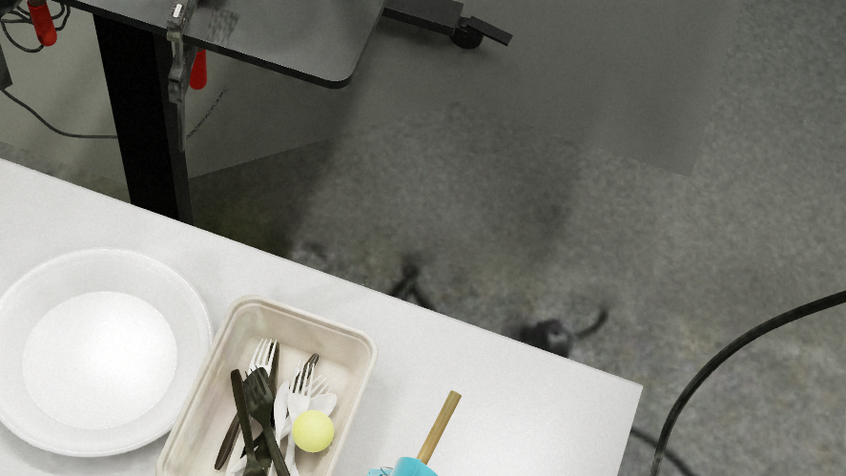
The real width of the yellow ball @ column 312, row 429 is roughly 39 millimetres.
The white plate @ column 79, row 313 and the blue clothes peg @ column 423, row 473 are 533 millimetres apart.
